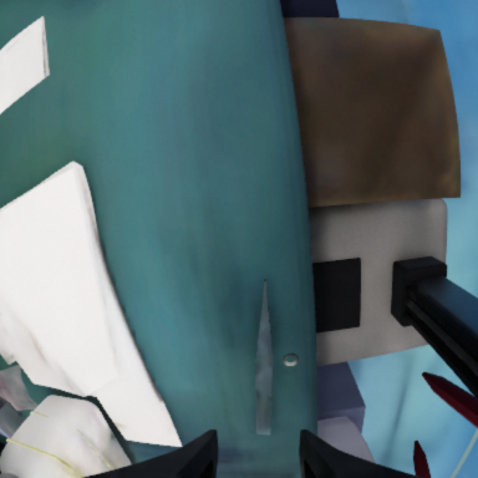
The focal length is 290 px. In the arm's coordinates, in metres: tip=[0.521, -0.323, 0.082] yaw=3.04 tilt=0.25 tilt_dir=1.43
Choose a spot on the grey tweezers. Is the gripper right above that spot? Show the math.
Grey tweezers: at (267, 350)
Spot straight below the gripper: (260, 370)
Error right in the picture ≈ 0.004 m
Error up in the picture ≈ 0.014 m
Picture right, in the arm's axes = (cos(yaw), sin(yaw)) = (cos(3.04), sin(3.04)) = (-0.995, 0.101)
Picture up, in the arm's axes = (-sin(yaw), cos(yaw)) = (-0.101, -0.995)
Move = error right × picture right + error up × picture up = 0.004 × (-0.995, 0.101) + 0.014 × (-0.101, -0.995) = (-0.005, -0.014) m
Goal = tip + move = (0.521, -0.323) + (-0.005, -0.014) = (0.516, -0.337) m
Length of the move = √((-0.005)² + (-0.014)²) = 0.015 m
Lined up (within 0.02 m)? 0.015 < 0.02, so yes
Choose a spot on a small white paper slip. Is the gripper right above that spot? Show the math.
Small white paper slip: at (6, 69)
Spot straight below the gripper: (260, 370)
Error right in the picture ≈ -0.174 m
Error up in the picture ≈ 0.196 m
Picture right, in the arm's axes = (cos(yaw), sin(yaw)) = (cos(3.04), sin(3.04)) = (-0.995, 0.101)
Picture up, in the arm's axes = (-sin(yaw), cos(yaw)) = (-0.101, -0.995)
Move = error right × picture right + error up × picture up = -0.174 × (-0.995, 0.101) + 0.196 × (-0.101, -0.995) = (0.153, -0.213) m
Goal = tip + move = (0.521, -0.323) + (0.153, -0.213) = (0.674, -0.536) m
Length of the move = √(0.153² + (-0.213)²) = 0.262 m
Lined up (within 0.02 m)? 0.262 ≥ 0.02, so no
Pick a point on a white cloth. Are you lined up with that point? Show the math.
White cloth: at (65, 279)
Spot straight below the gripper: (260, 370)
Error right in the picture ≈ -0.114 m
Error up in the picture ≈ 0.054 m
Picture right, in the arm's axes = (cos(yaw), sin(yaw)) = (cos(3.04), sin(3.04)) = (-0.995, 0.101)
Picture up, in the arm's axes = (-sin(yaw), cos(yaw)) = (-0.101, -0.995)
Move = error right × picture right + error up × picture up = -0.114 × (-0.995, 0.101) + 0.054 × (-0.101, -0.995) = (0.108, -0.065) m
Goal = tip + move = (0.521, -0.323) + (0.108, -0.065) = (0.629, -0.388) m
Length of the move = √(0.108² + (-0.065)²) = 0.126 m
Lined up (within 0.02 m)? 0.126 ≥ 0.02, so no
